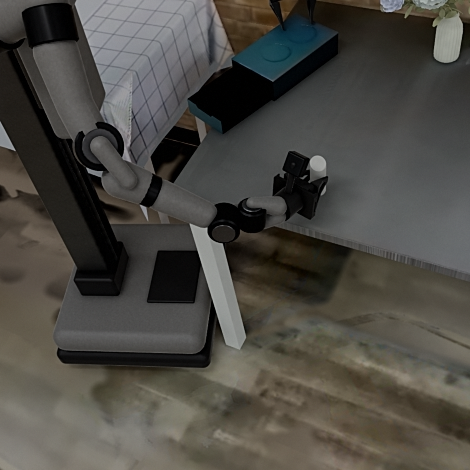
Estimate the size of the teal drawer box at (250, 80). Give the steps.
Actual size ≈ 42.5 cm
Endpoints: (198, 118), (326, 27)
Size in pixels = sqrt((326 - 198)^2 + (118 - 27)^2) = 157 px
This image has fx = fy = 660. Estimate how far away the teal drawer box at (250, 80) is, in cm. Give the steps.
Distance from the camera = focal length * actual size / size in pixels = 660 * 42.5 / 157 = 178.7 cm
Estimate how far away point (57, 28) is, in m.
1.124
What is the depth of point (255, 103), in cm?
165.3
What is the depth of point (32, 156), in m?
1.640
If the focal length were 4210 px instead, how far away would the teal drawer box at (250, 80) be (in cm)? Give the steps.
Distance from the camera = focal length * actual size / size in pixels = 4210 * 42.5 / 157 = 1139.6 cm
